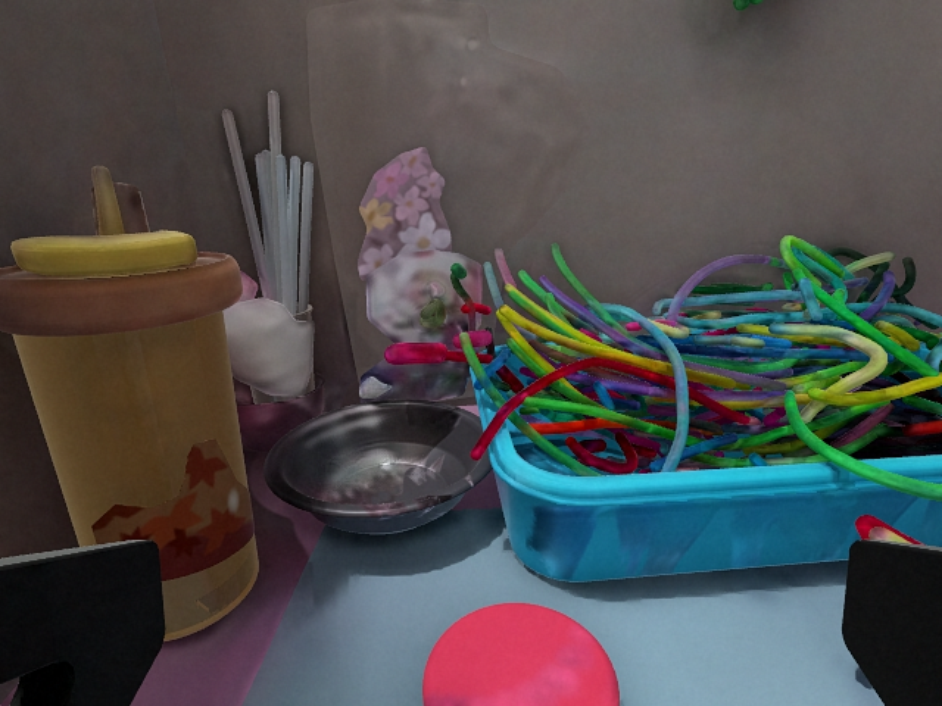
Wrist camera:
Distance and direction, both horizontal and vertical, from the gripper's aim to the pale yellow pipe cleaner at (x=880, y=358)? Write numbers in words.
two hundred eighteen millimetres to the right, two millimetres up
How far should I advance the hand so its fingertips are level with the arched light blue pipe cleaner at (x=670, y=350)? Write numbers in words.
two hundred fifty-three millimetres
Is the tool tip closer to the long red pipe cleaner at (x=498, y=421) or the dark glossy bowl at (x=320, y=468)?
the long red pipe cleaner
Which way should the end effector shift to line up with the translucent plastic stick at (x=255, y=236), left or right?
left
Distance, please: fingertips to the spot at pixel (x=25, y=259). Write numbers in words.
two hundred six millimetres
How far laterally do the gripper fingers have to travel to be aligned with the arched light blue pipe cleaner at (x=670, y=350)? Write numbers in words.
one hundred twenty-one millimetres to the right
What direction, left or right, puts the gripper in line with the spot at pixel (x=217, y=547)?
left
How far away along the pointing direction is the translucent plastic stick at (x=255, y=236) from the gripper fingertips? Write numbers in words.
three hundred forty-five millimetres
